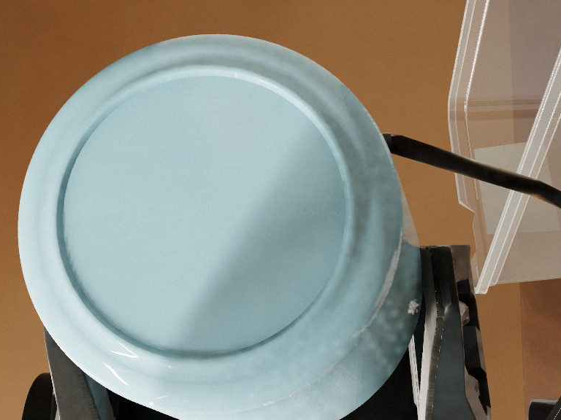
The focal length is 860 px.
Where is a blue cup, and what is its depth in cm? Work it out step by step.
Location: (236, 165)
Endpoints: (18, 227), (414, 227)
Size in the image = 414 - 18 = 396 px
Actual size ≈ 5.7 cm
Distance = focal length · actual size / size in the image = 860 · 5.7 / 396 = 12.4 cm
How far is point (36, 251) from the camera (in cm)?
12.2
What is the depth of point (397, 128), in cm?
91.2
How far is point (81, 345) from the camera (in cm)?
12.0
